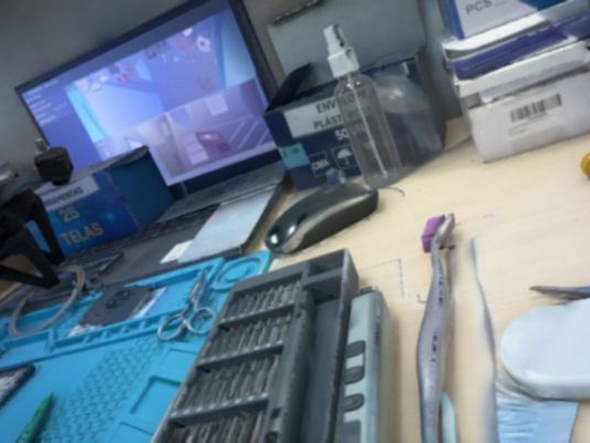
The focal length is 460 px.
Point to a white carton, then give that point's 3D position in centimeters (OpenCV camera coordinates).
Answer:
[581,96], at (22.6, -9.8, 35.7)

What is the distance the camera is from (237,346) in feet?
0.84

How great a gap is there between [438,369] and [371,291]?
6.7 centimetres

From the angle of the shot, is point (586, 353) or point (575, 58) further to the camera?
point (575, 58)

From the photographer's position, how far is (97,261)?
1.811ft

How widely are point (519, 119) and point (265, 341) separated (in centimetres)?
28.2

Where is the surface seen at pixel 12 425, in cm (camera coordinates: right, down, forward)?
(-18.8, 13.6, 31.3)

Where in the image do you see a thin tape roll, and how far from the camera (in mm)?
(14,315), 487 mm

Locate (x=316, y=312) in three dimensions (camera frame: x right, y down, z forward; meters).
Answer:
(0.012, 0.054, 0.272)

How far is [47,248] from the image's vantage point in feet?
2.14

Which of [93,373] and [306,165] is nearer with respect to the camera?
[93,373]

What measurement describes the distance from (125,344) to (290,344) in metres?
0.18

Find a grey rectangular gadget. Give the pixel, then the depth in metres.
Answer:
(365, 361), 0.200 metres

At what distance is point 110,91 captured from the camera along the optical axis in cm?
64.6

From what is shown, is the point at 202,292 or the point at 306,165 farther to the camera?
the point at 306,165

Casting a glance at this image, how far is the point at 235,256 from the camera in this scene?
1.373 feet

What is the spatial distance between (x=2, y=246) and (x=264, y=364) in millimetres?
342

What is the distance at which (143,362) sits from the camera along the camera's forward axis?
1.049 ft

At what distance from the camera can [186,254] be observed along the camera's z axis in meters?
0.45

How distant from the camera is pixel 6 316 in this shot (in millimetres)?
519
